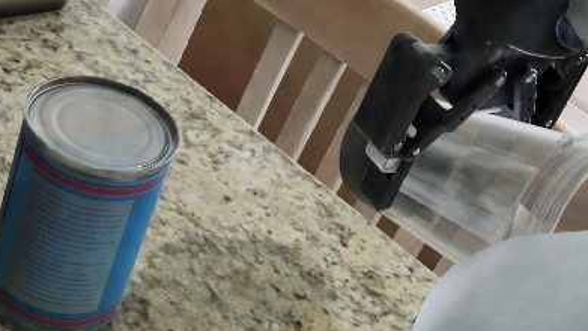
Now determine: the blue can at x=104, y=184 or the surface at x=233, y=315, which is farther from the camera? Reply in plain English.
The surface at x=233, y=315, it's more distant.
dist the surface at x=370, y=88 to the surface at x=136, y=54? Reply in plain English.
The distance is about 29.1 cm.
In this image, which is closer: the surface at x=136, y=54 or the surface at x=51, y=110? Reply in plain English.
I'd say the surface at x=51, y=110.
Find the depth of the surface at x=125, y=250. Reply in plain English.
Estimated at 51.3 cm.
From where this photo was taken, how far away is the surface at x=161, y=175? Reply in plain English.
Looks like 49.6 cm.
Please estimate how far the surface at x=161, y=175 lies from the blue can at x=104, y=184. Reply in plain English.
Roughly 3.1 cm in a straight line.
